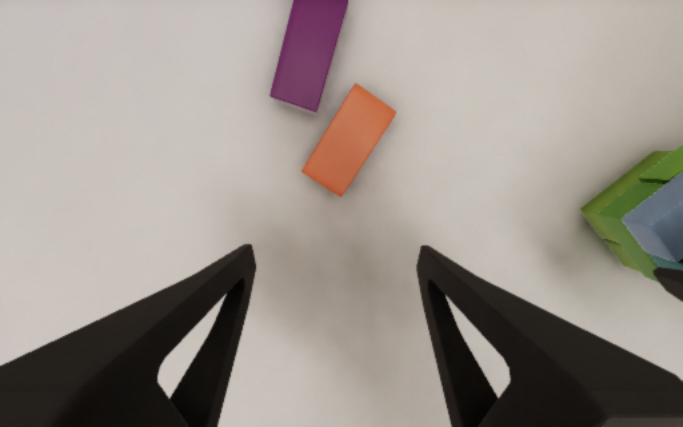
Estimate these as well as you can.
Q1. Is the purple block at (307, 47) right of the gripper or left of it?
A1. left

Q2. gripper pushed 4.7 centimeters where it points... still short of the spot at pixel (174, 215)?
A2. yes

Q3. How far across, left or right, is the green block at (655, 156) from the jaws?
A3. right by 19.7 centimeters

